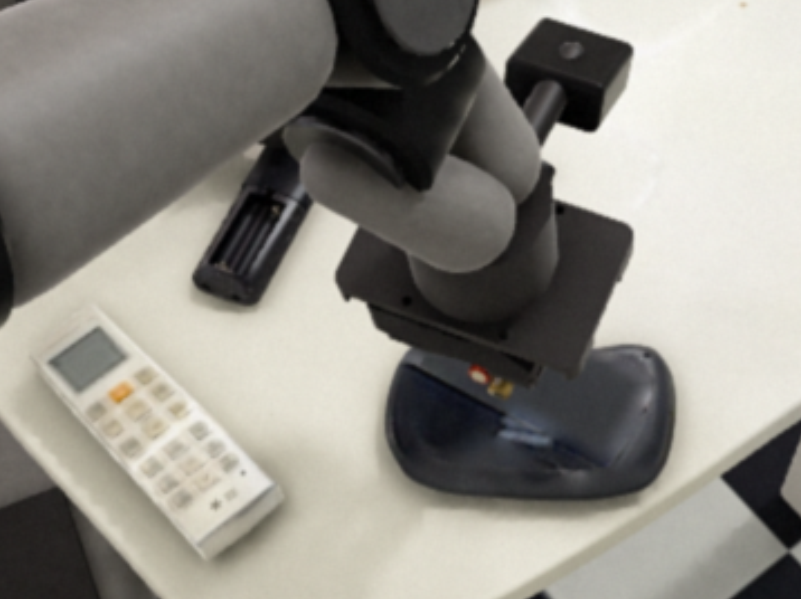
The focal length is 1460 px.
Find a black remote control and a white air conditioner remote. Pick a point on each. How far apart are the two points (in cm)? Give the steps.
Black remote control: at (258, 258), depth ≈ 73.0 cm
White air conditioner remote: at (206, 495), depth ≈ 66.7 cm
Difference across the image ≈ 11.6 cm
Depth difference = 73.0 − 66.7 = 6.3 cm
Total distance = √(difference across the image² + depth difference²) = √(11.6² + 6.3²) = 13.2 cm
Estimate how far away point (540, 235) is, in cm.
51.4
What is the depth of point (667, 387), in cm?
69.8
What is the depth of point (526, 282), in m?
0.53
